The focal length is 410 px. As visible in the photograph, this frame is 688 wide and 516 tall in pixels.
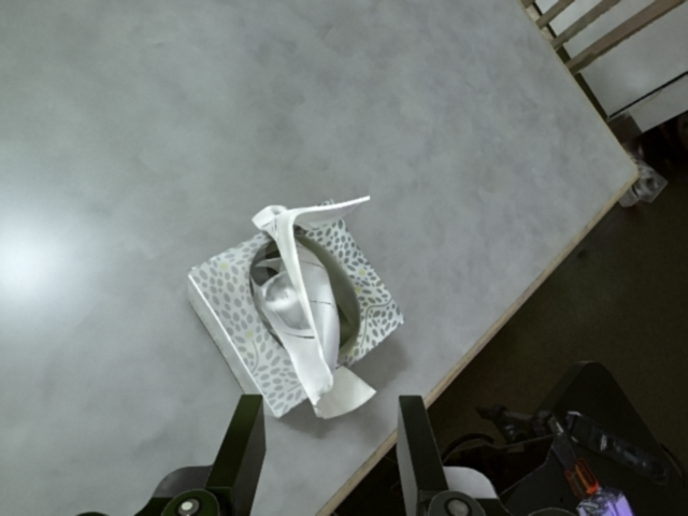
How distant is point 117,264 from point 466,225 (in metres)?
0.382

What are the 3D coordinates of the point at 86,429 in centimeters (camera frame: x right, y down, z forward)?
(-20.3, 13.5, 32.0)

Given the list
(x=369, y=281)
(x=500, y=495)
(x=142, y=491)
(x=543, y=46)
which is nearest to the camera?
(x=369, y=281)

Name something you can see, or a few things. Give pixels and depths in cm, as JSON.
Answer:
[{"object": "white tissue", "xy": [312, 358], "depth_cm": 21.7}, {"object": "chair", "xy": [589, 52], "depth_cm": 86.7}]

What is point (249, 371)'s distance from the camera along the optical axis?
25.1cm

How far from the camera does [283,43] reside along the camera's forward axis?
46.8 cm

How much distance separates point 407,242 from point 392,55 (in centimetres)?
25.0

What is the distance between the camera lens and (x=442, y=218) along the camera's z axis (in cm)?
49.3

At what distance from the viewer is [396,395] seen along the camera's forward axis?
1.376ft

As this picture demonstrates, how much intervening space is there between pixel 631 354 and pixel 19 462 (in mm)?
1933

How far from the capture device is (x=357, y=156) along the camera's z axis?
1.540 feet

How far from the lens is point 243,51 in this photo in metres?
0.447

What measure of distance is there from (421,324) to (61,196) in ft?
1.203

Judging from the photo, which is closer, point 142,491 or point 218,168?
point 142,491

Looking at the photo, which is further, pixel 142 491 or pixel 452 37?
pixel 452 37

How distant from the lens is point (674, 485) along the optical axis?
0.575m

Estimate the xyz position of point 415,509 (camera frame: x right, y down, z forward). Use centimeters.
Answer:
(1.7, 6.0, 9.7)

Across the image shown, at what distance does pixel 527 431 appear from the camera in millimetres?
518
